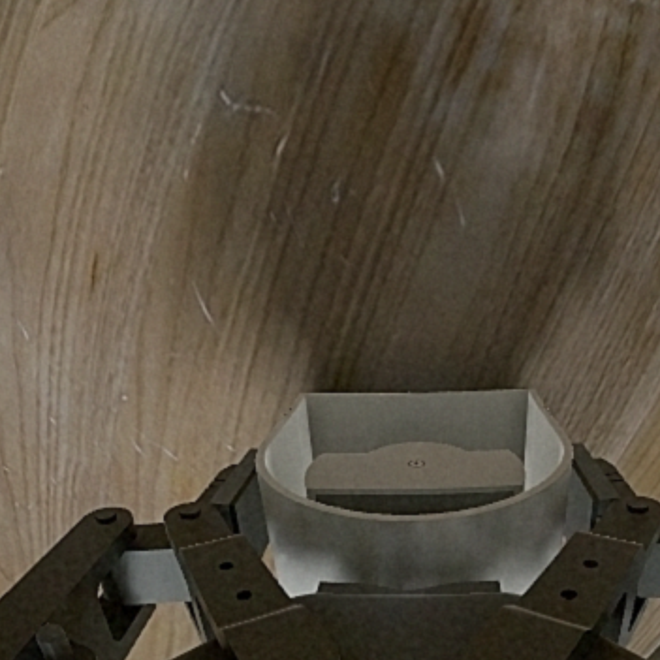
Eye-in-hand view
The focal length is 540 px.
1. Camera distance of pixel column 583, row 234? Round it.
17 cm
2. How far is pixel column 141, row 96 from me, looking through this camera? Round it.
17 cm
3. What's the extra depth of pixel column 429, row 264 beyond pixel column 414, row 533? Round it.
9 cm
4. Please tell me the depth of pixel column 96, row 239 as seen from the camera. Round it.
19 cm
5. Camera distance of pixel column 414, row 294? Round it.
19 cm
6. What is the depth value of pixel column 506, row 358? Round it.
19 cm
